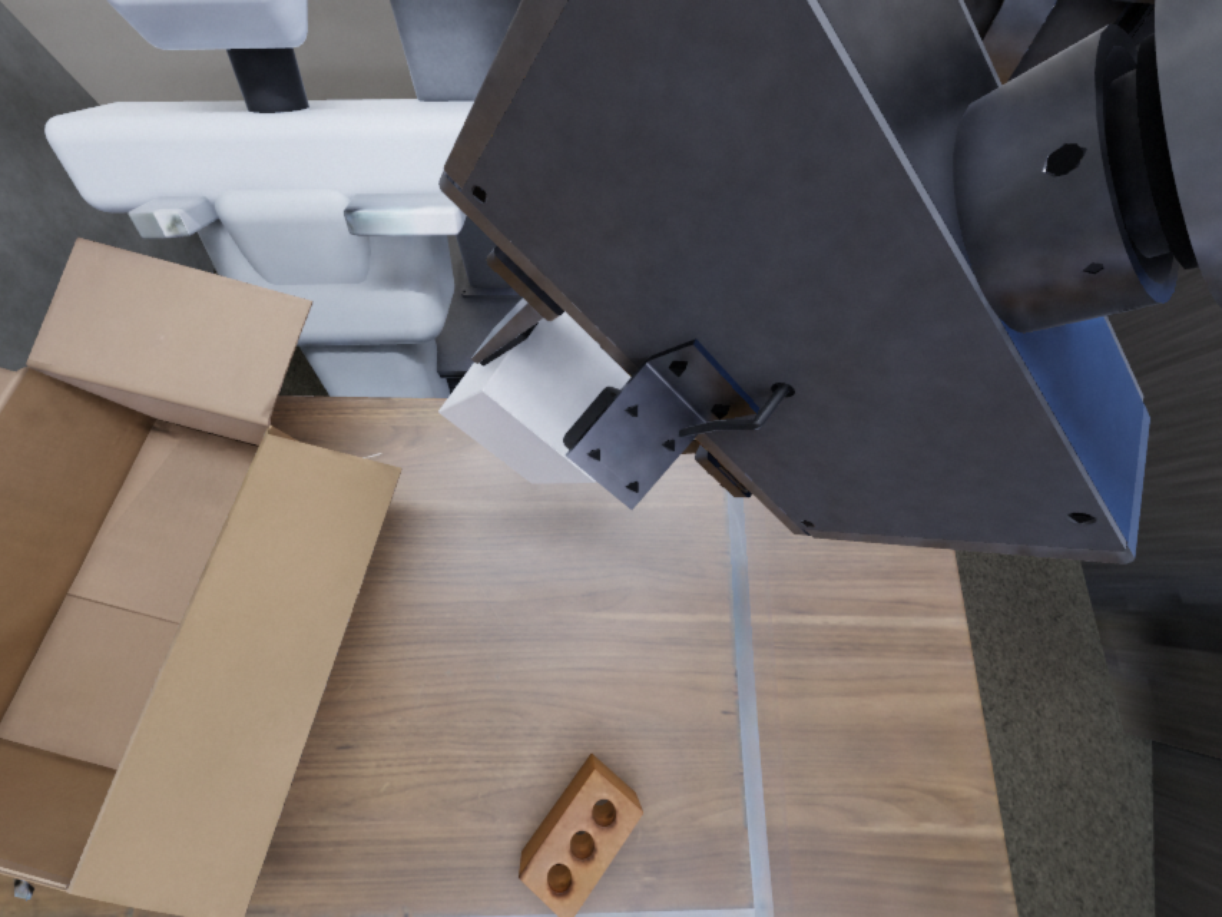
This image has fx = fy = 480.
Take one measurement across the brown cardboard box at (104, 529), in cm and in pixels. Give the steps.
Real size ≈ 42.6 cm
Endpoints: (10, 876), (177, 263)
Size in the image = sqrt((177 - 10)^2 + (876 - 263)^2) = 635 px
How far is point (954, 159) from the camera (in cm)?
7.5
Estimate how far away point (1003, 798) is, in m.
1.20
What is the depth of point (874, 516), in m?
0.14
